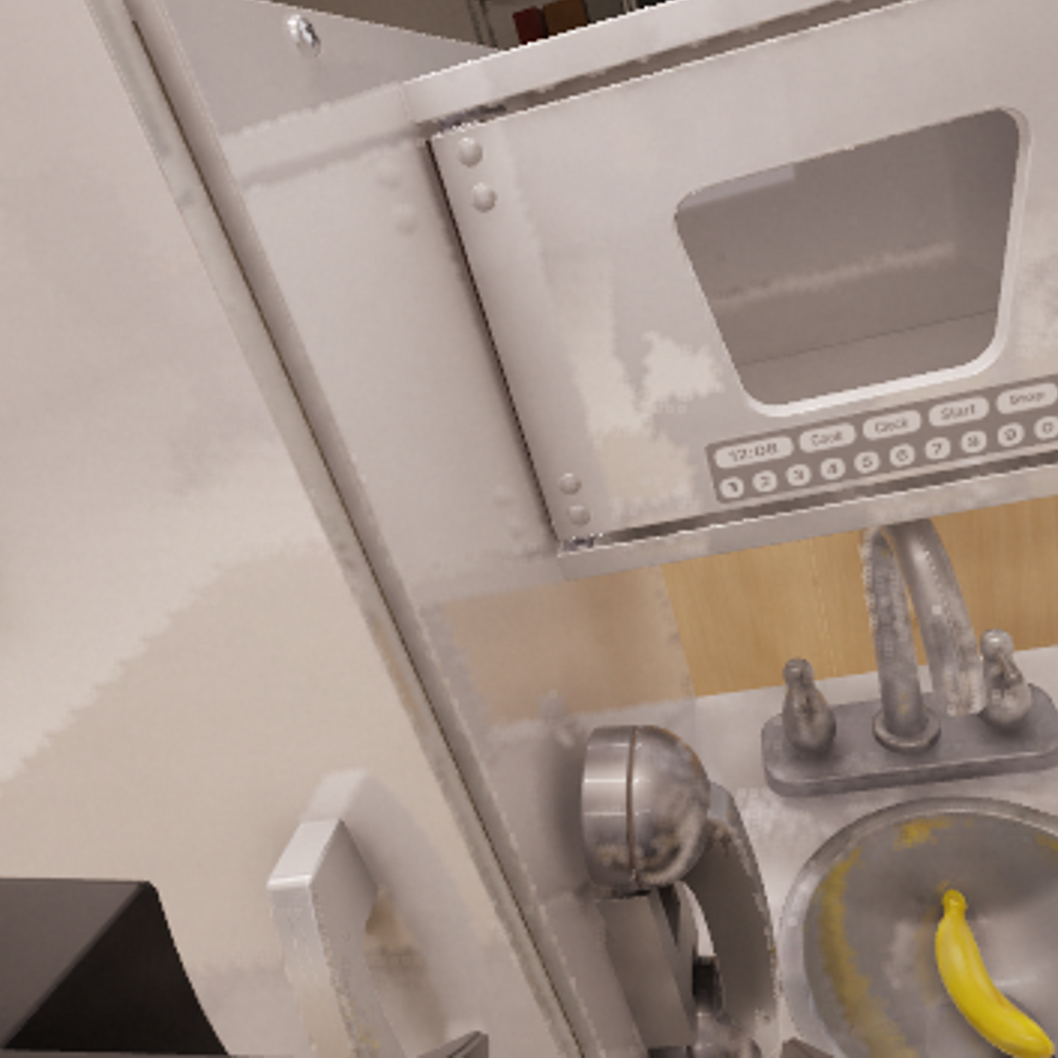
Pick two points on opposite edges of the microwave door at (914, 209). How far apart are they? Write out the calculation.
Physical span ≈ 12.9 cm
Edges: (859, 15), (986, 461)
Apparent span = √((986 - 859)² + (461 - 15)²) = 464 px
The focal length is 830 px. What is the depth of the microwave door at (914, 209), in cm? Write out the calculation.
Depth = focal length × physical span / apparent span = 830 × 12.9 / 464 = 23.1 cm
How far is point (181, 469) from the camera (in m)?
0.15
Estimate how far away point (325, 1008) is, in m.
0.17
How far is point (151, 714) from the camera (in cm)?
17.7
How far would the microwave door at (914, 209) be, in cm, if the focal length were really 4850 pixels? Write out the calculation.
Depth = focal length × physical span / apparent span = 4850 × 12.9 / 464 = 134.8 cm
